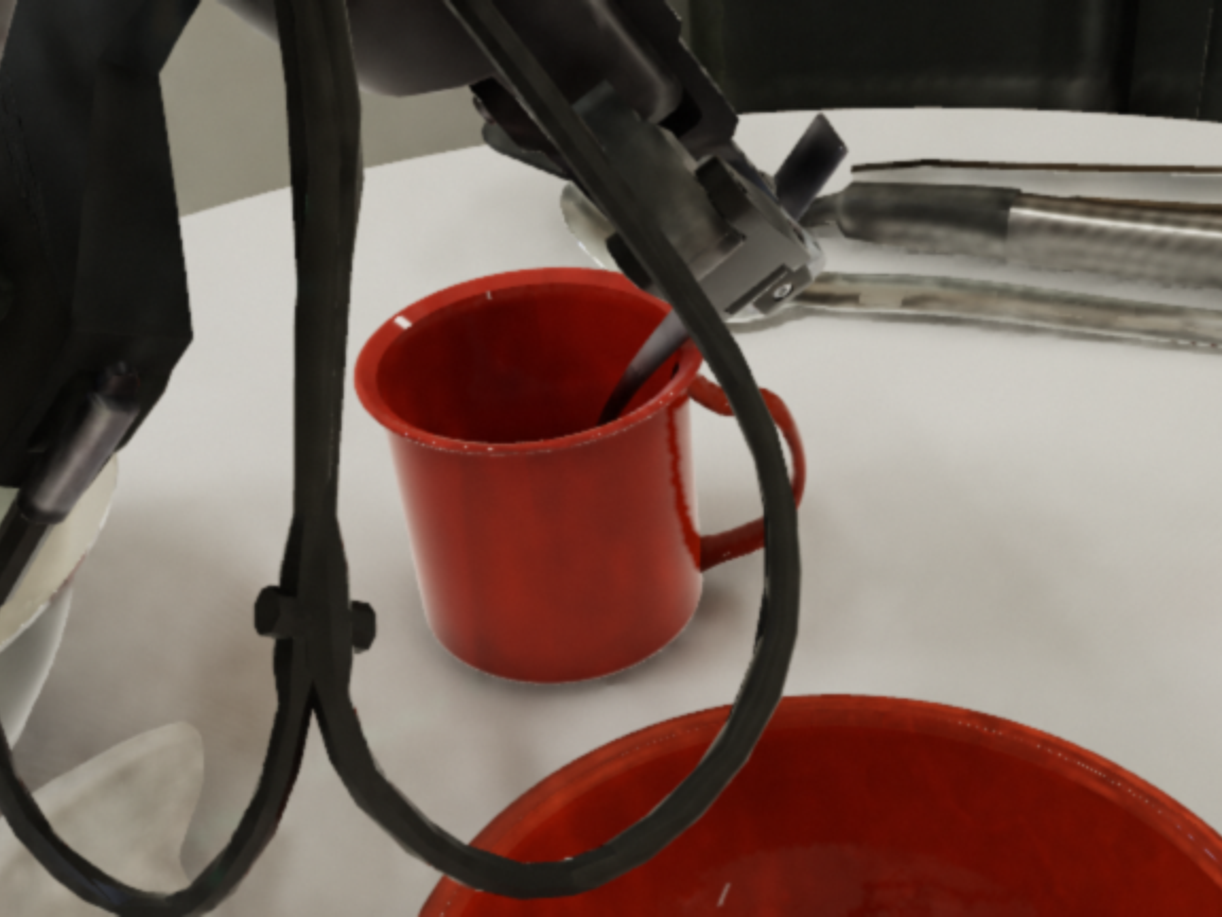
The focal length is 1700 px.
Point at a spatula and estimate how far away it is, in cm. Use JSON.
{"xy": [1153, 238], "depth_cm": 57.5}
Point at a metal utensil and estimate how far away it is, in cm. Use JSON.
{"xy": [815, 156], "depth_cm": 39.7}
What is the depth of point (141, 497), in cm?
54.8
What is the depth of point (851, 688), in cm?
43.8
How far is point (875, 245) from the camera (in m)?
0.63
